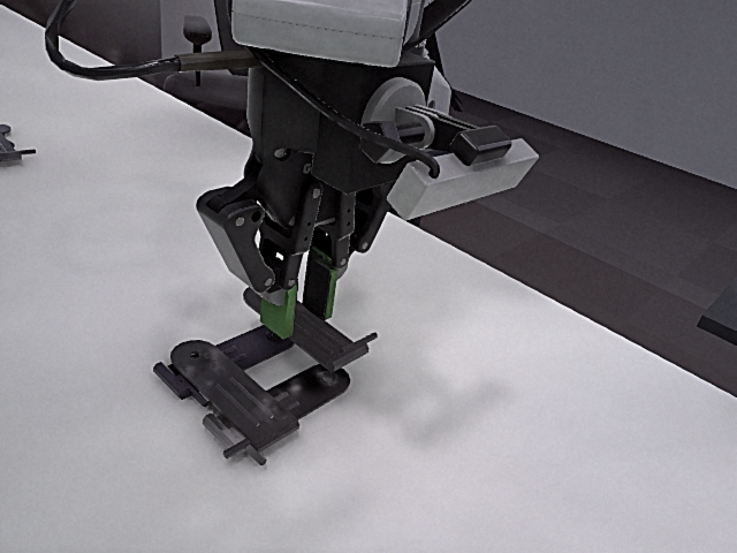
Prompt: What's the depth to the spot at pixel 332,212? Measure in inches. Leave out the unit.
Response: 13.7

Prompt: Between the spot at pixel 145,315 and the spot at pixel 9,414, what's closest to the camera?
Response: spot at pixel 9,414

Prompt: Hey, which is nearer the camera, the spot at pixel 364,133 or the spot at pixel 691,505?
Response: spot at pixel 364,133

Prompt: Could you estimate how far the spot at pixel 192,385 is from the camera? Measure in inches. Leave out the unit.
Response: 14.3

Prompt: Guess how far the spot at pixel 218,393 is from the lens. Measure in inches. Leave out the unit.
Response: 13.9

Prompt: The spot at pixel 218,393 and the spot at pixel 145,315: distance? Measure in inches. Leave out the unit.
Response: 4.2

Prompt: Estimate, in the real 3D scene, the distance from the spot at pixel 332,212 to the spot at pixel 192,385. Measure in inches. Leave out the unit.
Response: 5.3

